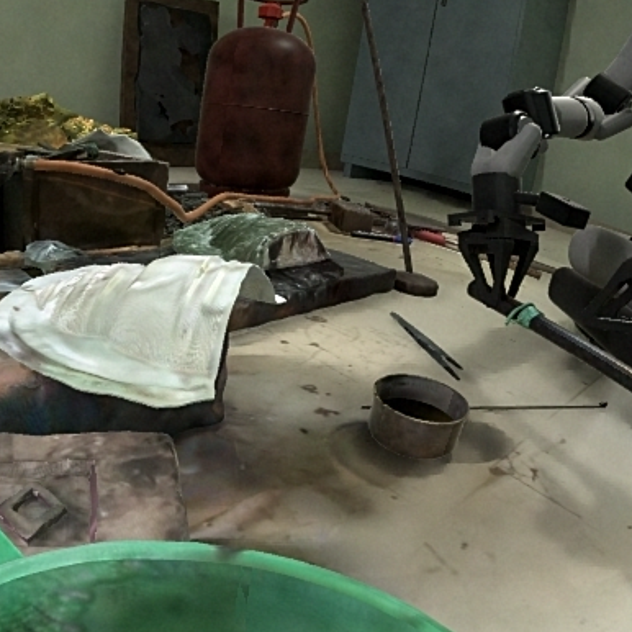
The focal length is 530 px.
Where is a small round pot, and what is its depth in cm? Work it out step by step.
Pixel: (416, 431)
Opposite edges: (370, 409), (463, 424)
Span in the image = sqrt((463 - 370)**2 + (424 - 409)**2) = 94 px
Real span ~ 7.8 cm
Distance from the camera = focal length * real span / span in the image = 530 * 7.8 / 94 = 44.0 cm
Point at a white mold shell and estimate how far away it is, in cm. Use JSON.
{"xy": [135, 328], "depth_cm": 31.5}
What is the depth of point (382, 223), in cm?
130.7
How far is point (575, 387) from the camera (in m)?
0.623
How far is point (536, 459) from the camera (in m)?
0.455
